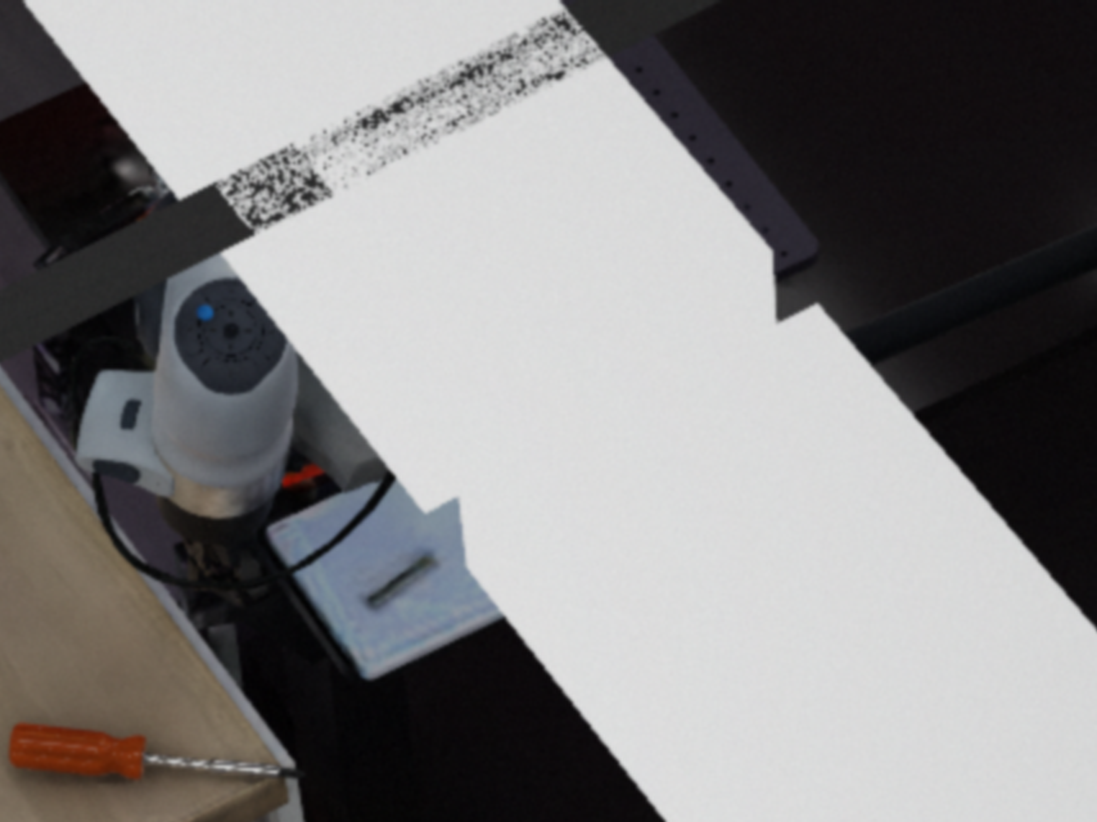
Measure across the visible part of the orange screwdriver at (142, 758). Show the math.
Actual size ≈ 18.6 cm
Edge pixels: (10, 744), (300, 775)
Apparent size = √((300 - 10)² + (775 - 744)²) = 292 px
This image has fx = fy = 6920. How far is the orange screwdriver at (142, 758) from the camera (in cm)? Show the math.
Depth = focal length × actual size / apparent size = 6920 × 18.6 / 292 = 440.8 cm
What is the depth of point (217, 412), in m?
4.20
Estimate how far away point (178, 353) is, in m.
4.19
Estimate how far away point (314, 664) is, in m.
4.89
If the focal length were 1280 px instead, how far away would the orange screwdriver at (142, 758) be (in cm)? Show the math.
Depth = focal length × actual size / apparent size = 1280 × 18.6 / 292 = 81.5 cm
